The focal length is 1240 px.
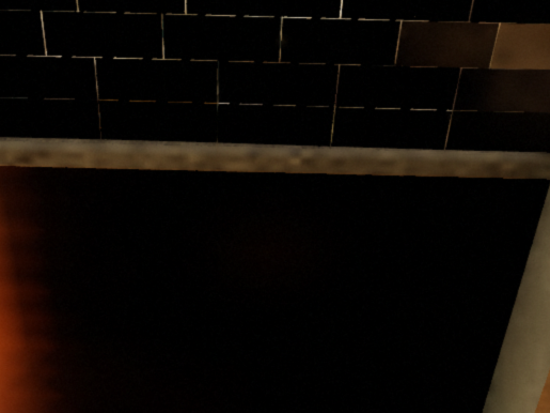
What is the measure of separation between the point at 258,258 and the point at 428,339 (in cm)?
22.8

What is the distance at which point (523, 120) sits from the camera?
3.671ft

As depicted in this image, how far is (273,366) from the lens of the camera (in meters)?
1.399

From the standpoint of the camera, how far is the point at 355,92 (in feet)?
3.583

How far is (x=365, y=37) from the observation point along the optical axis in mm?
1048

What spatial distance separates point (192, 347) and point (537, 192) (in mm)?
416

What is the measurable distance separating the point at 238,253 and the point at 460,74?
0.311m

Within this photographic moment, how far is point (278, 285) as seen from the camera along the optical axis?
1296mm

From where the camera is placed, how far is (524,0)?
3.353 feet

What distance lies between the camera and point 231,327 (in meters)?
1.347

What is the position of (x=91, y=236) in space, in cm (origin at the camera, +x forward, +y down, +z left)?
(123.8, 3.1, 18.4)

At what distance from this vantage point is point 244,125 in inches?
44.08

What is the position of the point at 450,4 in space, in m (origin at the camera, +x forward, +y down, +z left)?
(1.024, -0.165, -0.143)

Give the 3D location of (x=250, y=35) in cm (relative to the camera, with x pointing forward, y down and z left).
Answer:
(104.4, -14.3, 2.1)

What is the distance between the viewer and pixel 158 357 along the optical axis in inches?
54.55

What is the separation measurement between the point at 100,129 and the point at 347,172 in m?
0.231
